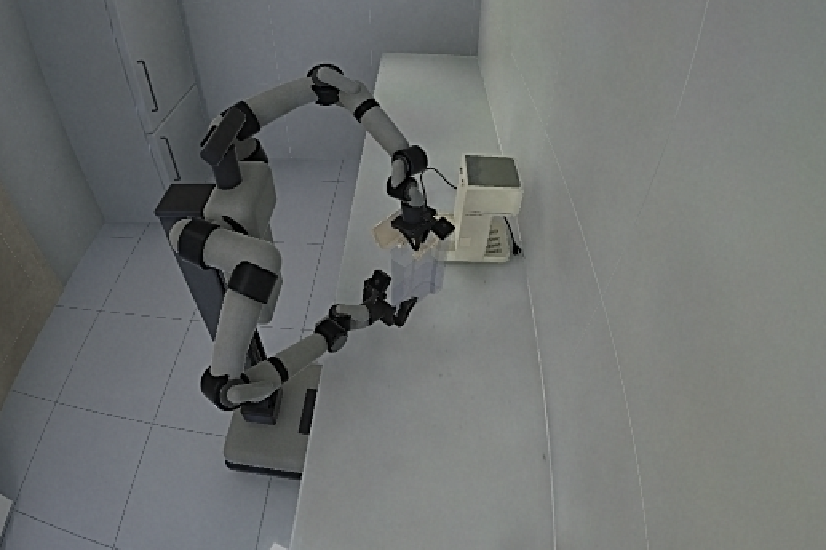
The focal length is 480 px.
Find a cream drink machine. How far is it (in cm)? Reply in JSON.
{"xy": [494, 178], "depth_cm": 127.3}
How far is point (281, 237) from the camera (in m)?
2.766
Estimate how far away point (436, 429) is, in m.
1.082
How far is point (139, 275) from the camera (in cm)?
261.6
